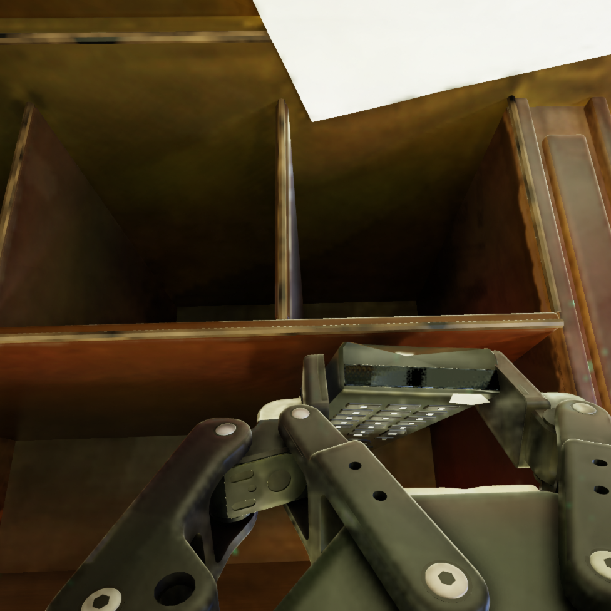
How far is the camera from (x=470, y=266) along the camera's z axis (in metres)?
0.299

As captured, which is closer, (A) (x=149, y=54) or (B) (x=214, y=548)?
(B) (x=214, y=548)

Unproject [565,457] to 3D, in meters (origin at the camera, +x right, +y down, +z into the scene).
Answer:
(0.050, 0.029, 0.091)

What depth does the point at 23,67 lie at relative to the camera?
22.1 centimetres

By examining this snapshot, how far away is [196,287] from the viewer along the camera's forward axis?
424 millimetres

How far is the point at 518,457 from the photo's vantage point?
13.2 centimetres

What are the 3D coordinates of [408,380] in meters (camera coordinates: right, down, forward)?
(0.030, 0.022, 0.142)

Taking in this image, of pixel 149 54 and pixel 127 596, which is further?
pixel 149 54

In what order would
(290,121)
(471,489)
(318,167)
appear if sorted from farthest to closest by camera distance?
(318,167), (290,121), (471,489)

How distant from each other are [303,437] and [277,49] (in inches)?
6.66

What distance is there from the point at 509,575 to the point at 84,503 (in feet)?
1.324

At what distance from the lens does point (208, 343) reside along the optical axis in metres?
0.196

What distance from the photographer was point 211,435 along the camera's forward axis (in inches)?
4.46

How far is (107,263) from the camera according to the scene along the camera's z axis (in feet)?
1.018

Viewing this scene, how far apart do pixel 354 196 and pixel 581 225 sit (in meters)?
0.137

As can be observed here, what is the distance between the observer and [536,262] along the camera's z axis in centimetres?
20.9

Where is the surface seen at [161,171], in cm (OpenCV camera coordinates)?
(-8.0, -7.5, 28.5)

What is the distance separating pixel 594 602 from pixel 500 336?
0.459ft

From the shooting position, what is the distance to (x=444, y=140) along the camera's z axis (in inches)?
10.32

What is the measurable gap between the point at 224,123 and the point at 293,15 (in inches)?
2.68

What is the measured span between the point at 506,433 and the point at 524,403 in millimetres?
17

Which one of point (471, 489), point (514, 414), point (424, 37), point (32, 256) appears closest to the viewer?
point (471, 489)

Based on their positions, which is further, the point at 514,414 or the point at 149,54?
the point at 149,54
